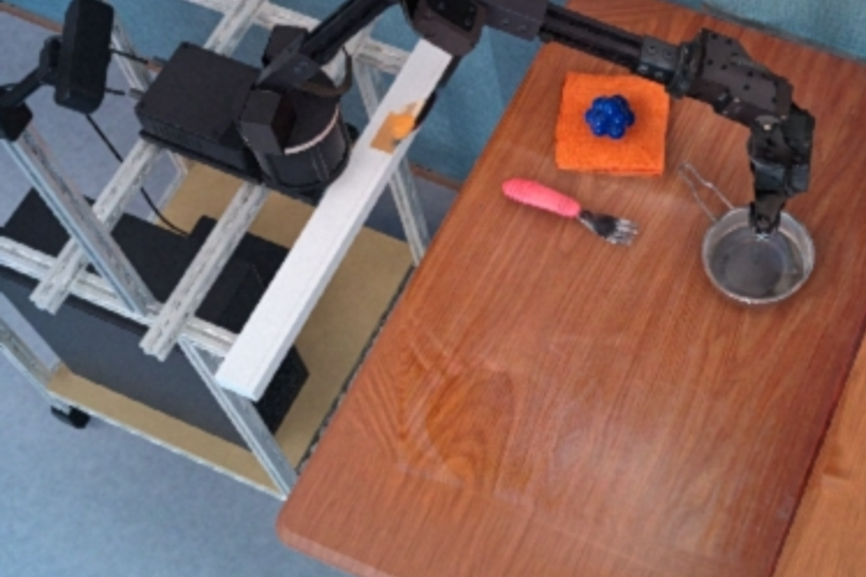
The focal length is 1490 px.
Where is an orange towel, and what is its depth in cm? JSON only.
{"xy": [633, 156], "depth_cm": 140.7}
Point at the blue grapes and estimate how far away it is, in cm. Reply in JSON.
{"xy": [600, 117], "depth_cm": 139.8}
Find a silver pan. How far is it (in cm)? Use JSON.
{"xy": [767, 269], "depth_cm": 134.4}
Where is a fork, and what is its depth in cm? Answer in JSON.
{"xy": [533, 195], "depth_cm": 138.1}
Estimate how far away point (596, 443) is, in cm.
127.4
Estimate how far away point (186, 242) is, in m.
1.602
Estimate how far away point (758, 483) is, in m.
1.249
